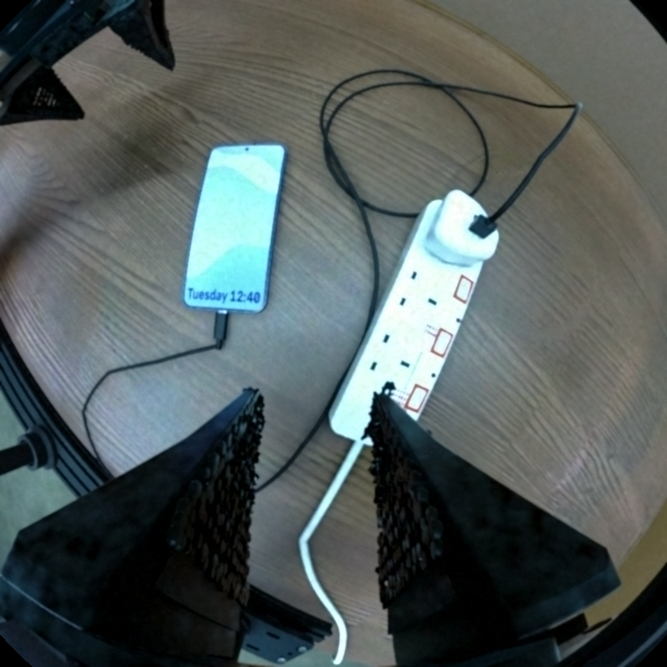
Depth comparison between the blue phone at (233, 269) and the large black usb plug at (485, 227): which is farther? the blue phone
Is the point at (582, 285) less than 0.2 m out from the lens? (yes/no) no
Find which of the black charging cable at (518, 190) and the white charger plug at (445, 222) lies farther from the camera. the white charger plug
Find the distance between the white cord at (352, 458) and the camera. I need it in m. 0.239 m
what is distance of the point at (174, 422) to the camera
I need it in m. 0.250 m
Please report the distance between the lens and the point at (162, 317). I need it in m. 0.250 m
